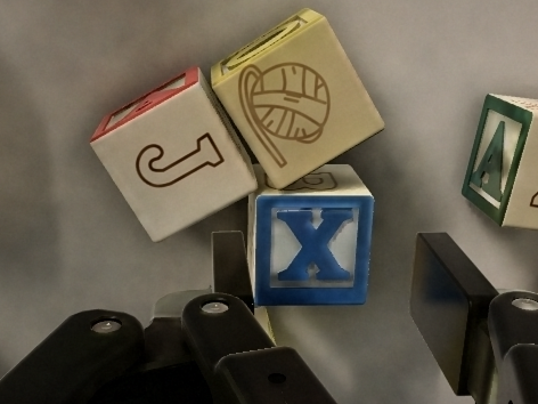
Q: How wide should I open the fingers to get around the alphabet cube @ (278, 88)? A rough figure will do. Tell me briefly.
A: roughly 3 centimetres
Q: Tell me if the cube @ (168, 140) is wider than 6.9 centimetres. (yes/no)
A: No.
